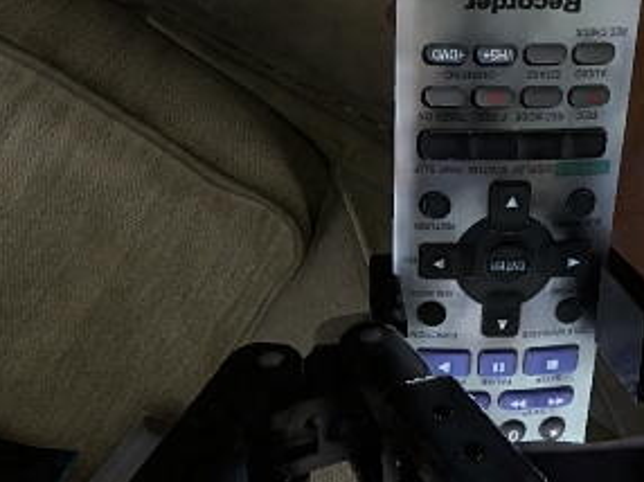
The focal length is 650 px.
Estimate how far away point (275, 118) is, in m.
0.485
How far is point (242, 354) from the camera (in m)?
0.115
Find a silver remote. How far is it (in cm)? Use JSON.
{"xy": [480, 278], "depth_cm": 14.9}
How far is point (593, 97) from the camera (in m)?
0.135
